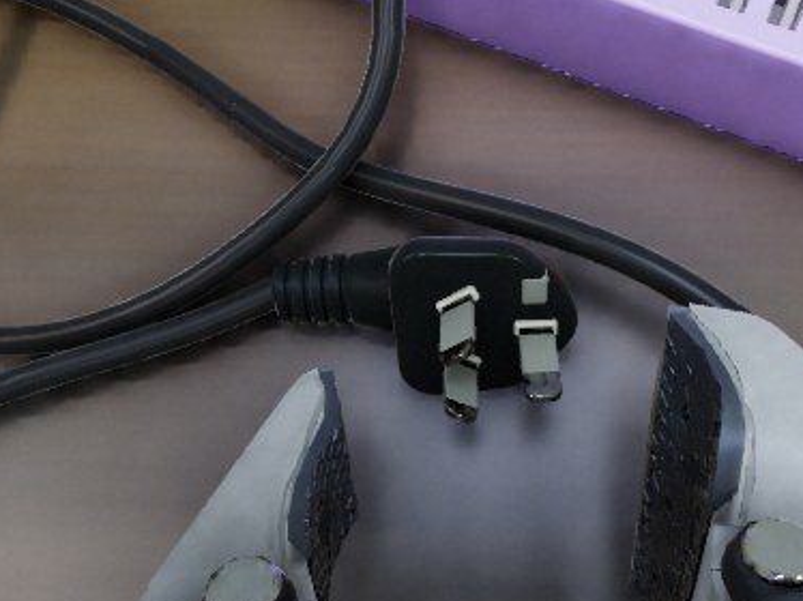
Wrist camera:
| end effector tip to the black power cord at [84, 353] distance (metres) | 0.08 |
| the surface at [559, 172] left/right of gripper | right |
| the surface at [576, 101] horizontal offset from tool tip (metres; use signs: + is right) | 0.02 |
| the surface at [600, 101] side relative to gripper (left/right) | right |
